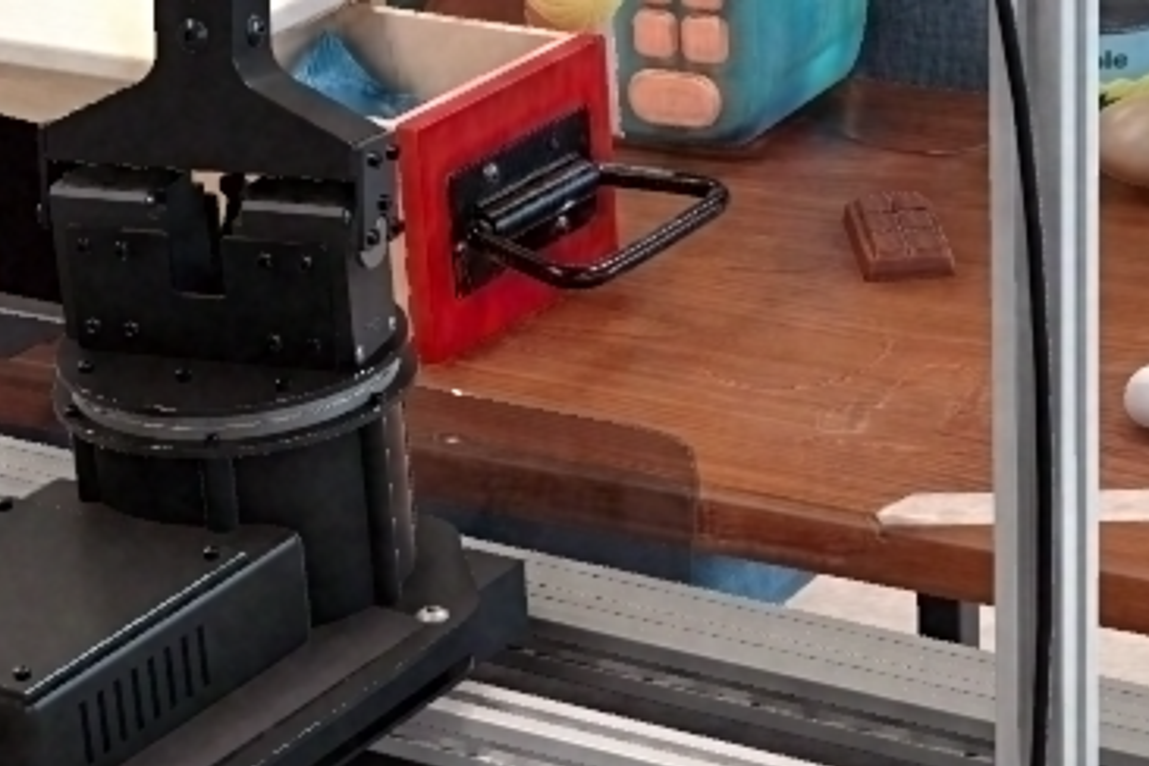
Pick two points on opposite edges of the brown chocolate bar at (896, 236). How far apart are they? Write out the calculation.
Physical size ~ 3.3 cm
Edge pixels: (850, 241), (941, 233)
Apparent size = sqrt((941 - 850)**2 + (241 - 233)**2) = 91 px
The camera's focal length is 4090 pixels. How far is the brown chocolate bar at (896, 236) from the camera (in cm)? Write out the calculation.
Depth = focal length * physical size / apparent size = 4090 * 3.3 / 91 = 148.3 cm
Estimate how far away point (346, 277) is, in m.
1.11
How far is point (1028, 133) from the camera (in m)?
0.95
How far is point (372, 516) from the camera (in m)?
1.14
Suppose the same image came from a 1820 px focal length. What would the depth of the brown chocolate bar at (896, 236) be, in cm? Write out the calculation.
Depth = focal length * physical size / apparent size = 1820 * 3.3 / 91 = 66.0 cm
